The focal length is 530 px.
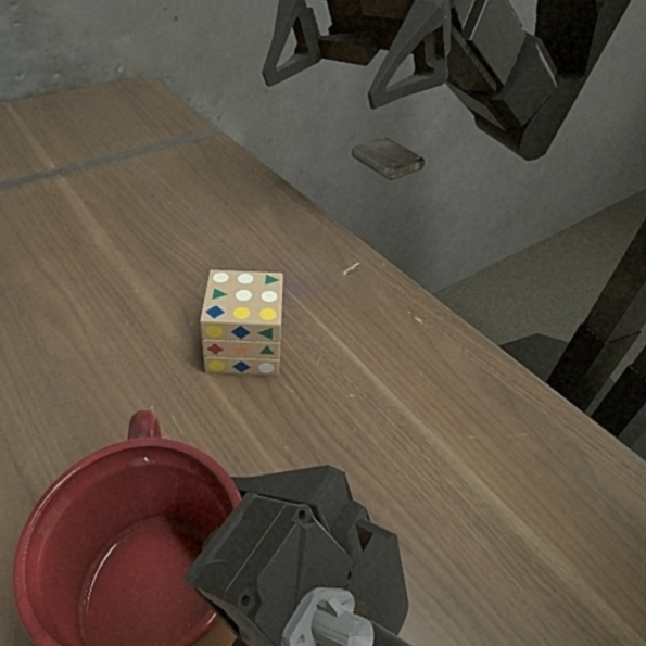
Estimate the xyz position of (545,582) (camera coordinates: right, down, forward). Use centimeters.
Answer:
(12.7, 14.8, 32.2)

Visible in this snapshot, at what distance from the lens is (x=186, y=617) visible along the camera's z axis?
0.26 metres

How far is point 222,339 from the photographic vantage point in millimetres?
377

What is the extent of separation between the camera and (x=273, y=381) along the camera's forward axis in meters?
0.41

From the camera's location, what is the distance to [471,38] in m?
0.52

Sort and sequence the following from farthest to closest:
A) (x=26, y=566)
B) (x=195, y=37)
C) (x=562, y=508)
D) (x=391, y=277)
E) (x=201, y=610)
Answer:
(x=195, y=37)
(x=391, y=277)
(x=562, y=508)
(x=201, y=610)
(x=26, y=566)

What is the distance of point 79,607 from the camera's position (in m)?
0.25

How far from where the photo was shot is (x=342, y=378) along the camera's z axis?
1.357 ft

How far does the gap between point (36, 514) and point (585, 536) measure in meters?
0.31

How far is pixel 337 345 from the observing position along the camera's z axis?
1.434 ft

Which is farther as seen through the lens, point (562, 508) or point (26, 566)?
point (562, 508)

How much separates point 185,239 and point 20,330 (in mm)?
174

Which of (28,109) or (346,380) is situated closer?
(346,380)

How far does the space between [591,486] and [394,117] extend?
3.325ft

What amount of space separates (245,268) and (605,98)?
172.8 centimetres

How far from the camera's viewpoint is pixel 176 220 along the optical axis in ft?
1.77

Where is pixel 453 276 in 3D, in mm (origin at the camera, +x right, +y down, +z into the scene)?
(442, -162, 1849)
